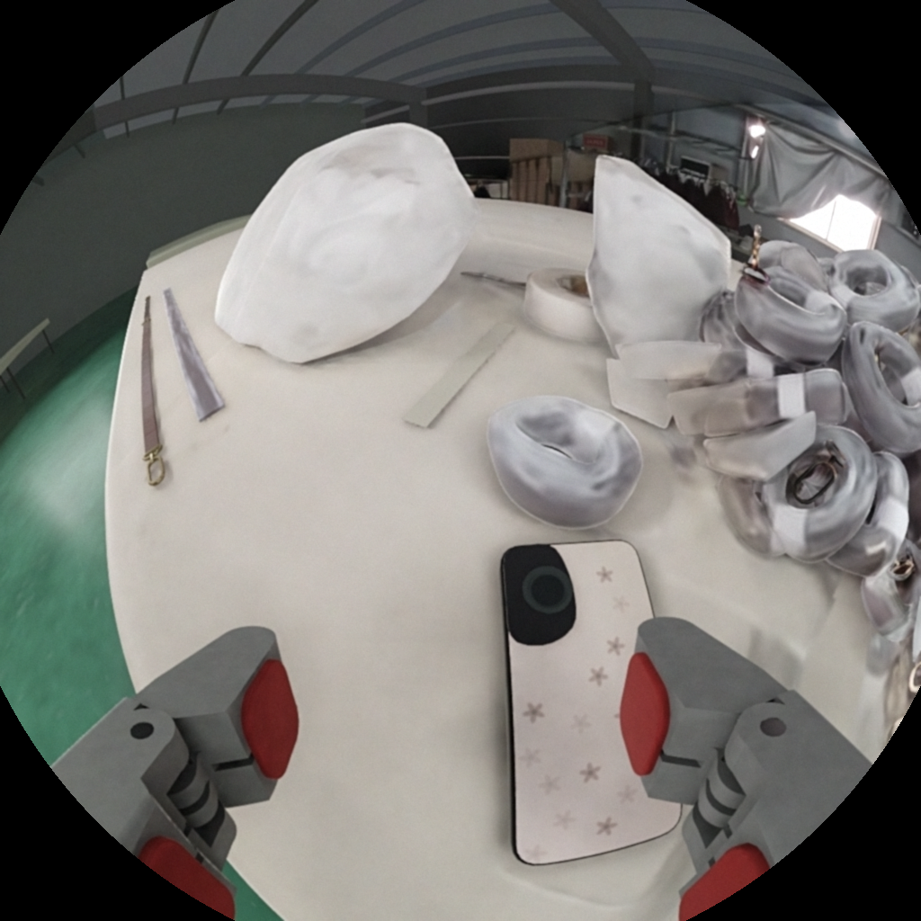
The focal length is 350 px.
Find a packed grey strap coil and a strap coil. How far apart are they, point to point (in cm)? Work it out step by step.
Packed grey strap coil: pixel (599, 487), depth ~ 17.2 cm
Strap coil: pixel (782, 301), depth ~ 15.3 cm
Offset across the image ~ 19.4 cm
Depth offset = 17.2 - 15.3 = 1.9 cm
Total distance = sqrt(offset across the image**2 + depth offset**2) = sqrt(19.4**2 + 1.9**2) = 19.5 cm
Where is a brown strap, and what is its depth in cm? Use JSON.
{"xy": [150, 433], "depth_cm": 25.2}
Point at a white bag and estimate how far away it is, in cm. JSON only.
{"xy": [637, 274], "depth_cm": 24.3}
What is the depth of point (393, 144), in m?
0.31
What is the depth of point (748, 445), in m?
0.17
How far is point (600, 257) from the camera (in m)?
0.26
